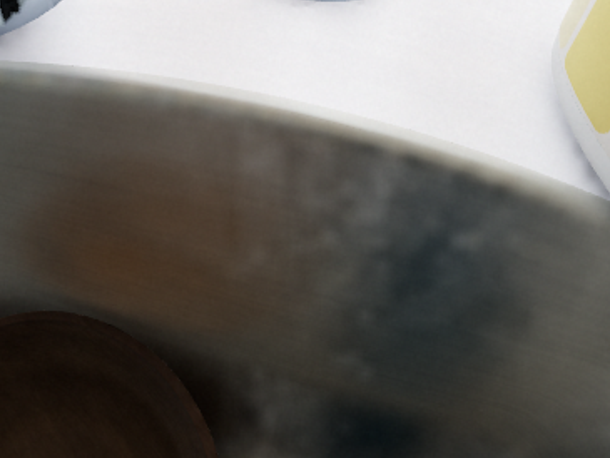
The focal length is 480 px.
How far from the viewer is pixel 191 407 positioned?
195 mm

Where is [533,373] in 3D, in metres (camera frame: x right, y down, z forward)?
(0.078, 0.046, 0.145)

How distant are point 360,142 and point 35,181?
0.316 feet

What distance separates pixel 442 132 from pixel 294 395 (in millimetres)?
174

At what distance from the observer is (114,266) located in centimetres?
16.4

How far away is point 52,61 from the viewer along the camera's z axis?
0.092m

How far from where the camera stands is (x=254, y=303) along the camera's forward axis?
157 millimetres

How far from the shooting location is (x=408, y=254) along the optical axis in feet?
0.362

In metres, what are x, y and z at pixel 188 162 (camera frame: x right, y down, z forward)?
(-0.025, -0.015, 0.103)

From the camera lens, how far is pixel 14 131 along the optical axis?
107 millimetres

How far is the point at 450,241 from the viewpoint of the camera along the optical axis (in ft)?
0.334

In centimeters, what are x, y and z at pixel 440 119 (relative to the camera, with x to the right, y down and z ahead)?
(2.5, -2.1, 8.8)

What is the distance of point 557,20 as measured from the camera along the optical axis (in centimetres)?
11.3

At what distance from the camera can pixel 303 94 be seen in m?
0.088
